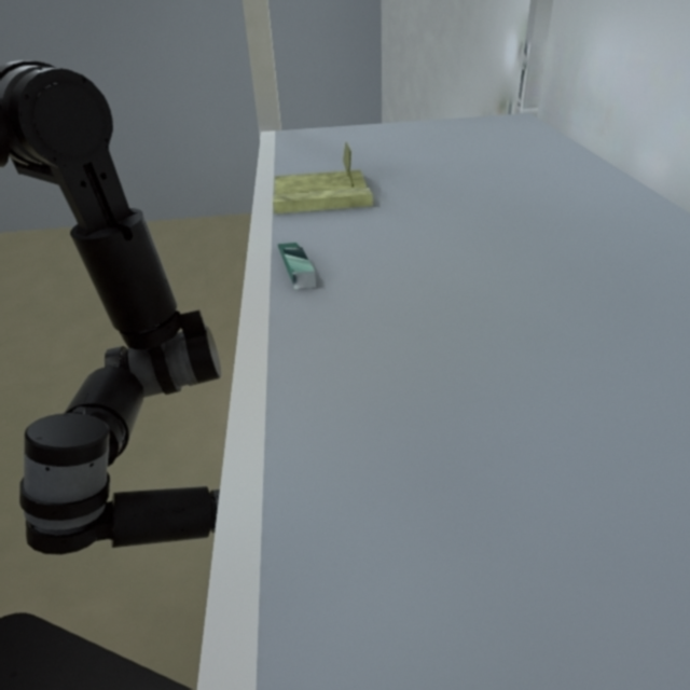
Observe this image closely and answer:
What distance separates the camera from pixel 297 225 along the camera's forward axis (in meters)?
0.647

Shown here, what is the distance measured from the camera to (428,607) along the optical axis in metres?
0.265

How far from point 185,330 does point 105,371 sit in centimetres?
11.2

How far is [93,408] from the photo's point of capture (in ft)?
1.927

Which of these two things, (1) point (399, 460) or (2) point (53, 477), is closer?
(1) point (399, 460)

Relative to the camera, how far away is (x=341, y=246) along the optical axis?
23.49 inches

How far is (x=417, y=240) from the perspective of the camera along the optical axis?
23.59 inches

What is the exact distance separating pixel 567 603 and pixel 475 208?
1.620ft

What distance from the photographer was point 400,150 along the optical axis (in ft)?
2.867

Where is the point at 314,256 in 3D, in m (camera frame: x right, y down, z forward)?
(-0.032, -0.092, 0.580)

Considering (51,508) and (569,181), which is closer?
(51,508)

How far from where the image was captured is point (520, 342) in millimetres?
438

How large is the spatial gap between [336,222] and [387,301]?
189 mm

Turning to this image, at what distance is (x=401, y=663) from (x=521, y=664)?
51 millimetres

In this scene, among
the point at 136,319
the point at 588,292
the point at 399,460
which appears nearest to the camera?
the point at 399,460

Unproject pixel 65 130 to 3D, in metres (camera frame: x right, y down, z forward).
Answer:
(-0.279, -0.214, 0.563)

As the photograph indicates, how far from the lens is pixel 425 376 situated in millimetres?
408
